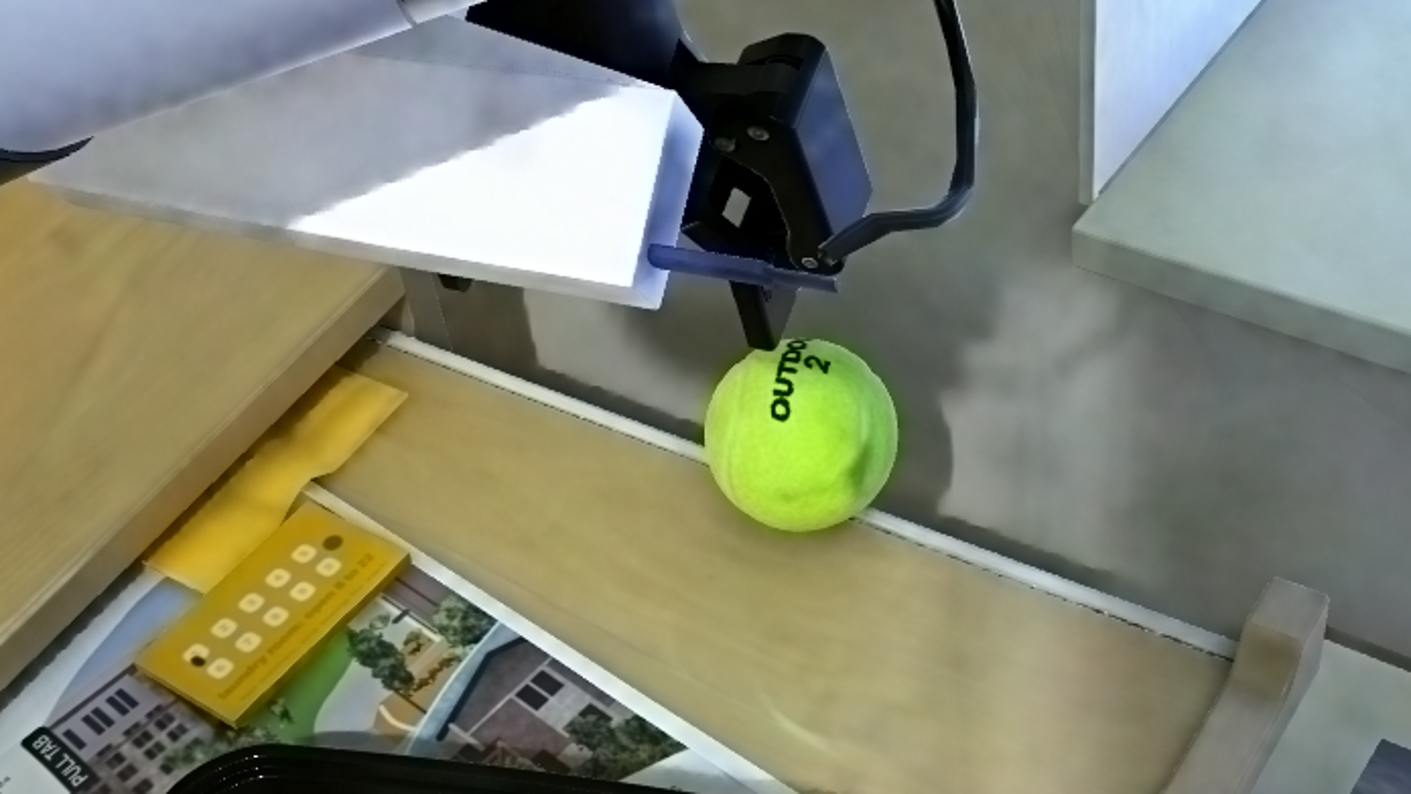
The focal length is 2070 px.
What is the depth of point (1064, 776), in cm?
64.3
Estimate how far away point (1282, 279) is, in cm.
66.9
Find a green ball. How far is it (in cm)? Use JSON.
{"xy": [788, 443], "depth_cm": 68.5}
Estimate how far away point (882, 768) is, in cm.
65.6
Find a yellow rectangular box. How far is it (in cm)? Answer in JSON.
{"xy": [309, 583], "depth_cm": 73.1}
